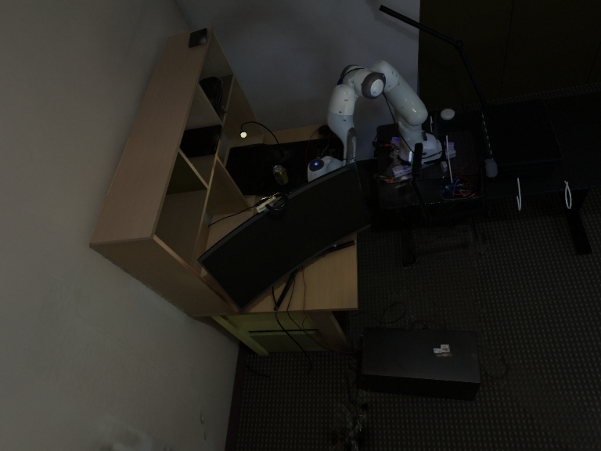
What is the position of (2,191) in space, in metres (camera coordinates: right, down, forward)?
(-0.870, -0.100, 1.194)

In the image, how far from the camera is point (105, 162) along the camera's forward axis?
5.290 feet

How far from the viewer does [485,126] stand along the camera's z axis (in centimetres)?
208.2

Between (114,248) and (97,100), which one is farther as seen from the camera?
(97,100)

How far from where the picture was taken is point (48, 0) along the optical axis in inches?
55.99

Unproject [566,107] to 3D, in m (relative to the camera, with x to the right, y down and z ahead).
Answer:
(1.392, -0.615, 2.134)

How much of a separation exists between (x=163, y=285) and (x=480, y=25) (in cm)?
259.6

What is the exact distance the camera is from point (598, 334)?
7.230 feet

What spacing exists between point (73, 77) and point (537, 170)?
2016 mm

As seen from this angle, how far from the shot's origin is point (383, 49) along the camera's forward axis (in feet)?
8.135

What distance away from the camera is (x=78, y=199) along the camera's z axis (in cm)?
146.4

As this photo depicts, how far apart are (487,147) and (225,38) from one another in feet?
5.344

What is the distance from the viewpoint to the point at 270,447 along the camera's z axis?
2.360 m

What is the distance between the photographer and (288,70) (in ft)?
8.614

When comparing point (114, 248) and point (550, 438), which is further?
point (550, 438)

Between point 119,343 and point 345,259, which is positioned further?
point 345,259

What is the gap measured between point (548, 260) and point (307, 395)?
167.6 cm
